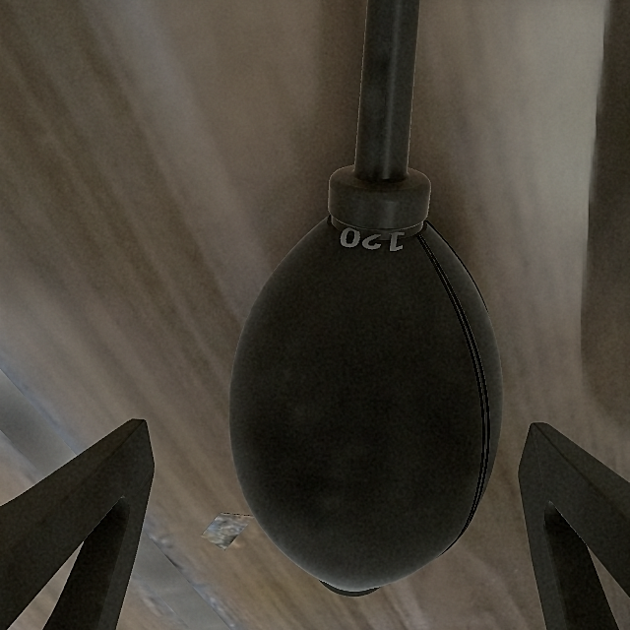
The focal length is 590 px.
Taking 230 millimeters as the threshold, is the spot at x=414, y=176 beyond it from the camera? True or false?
false
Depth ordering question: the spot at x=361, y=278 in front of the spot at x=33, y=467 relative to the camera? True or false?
true
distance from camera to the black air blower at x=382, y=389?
87 millimeters
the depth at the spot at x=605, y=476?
87 millimeters
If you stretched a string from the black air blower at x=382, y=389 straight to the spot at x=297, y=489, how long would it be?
23 millimeters
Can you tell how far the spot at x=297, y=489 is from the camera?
96 millimeters
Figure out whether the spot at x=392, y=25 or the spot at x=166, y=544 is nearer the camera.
the spot at x=392, y=25
